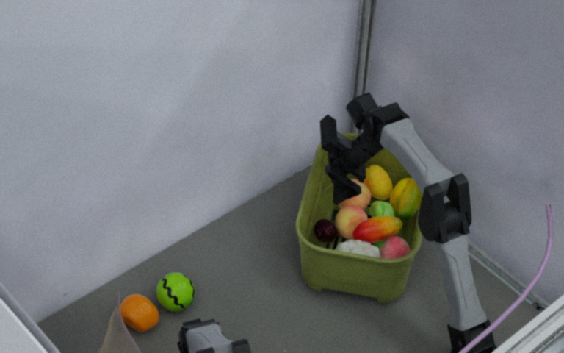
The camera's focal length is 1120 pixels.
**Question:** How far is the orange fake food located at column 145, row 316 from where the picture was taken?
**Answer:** 2.43 m

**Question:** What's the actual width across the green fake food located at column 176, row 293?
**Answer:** 0.08 m

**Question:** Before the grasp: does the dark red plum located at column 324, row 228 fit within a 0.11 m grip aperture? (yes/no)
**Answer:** Yes

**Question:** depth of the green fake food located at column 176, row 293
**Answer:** 2.45 m

